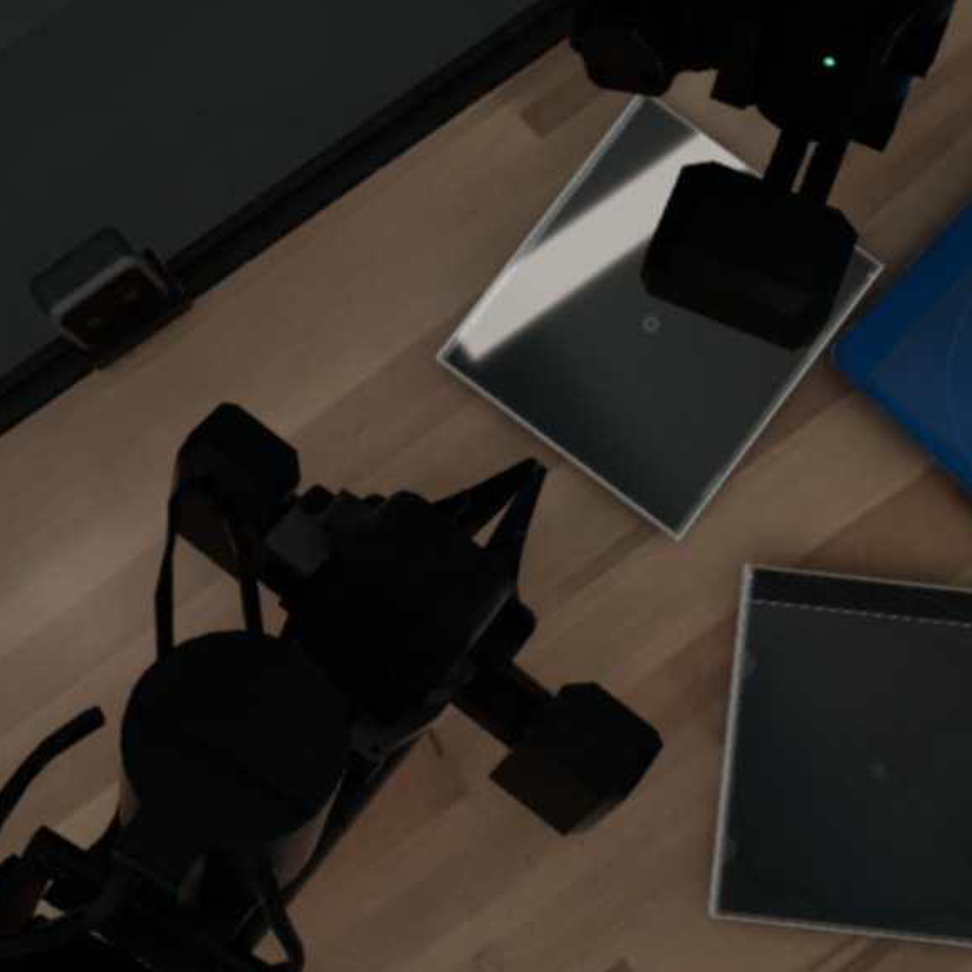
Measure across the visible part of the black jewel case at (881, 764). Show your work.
True size ≈ 14.1 cm
Endpoints: (865, 933), (900, 581)
Apparent size = √((900 − 865)² + (933 − 581)²) = 354 px
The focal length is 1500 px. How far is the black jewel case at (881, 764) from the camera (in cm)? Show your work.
Depth = focal length × true size ÷ apparent size = 1500 × 14.1 ÷ 354 = 59.7 cm
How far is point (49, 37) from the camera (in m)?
1.408
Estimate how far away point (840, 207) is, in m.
0.633
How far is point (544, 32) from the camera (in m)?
0.636
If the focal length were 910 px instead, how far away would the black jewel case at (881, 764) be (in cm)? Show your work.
Depth = focal length × true size ÷ apparent size = 910 × 14.1 ÷ 354 = 36.2 cm
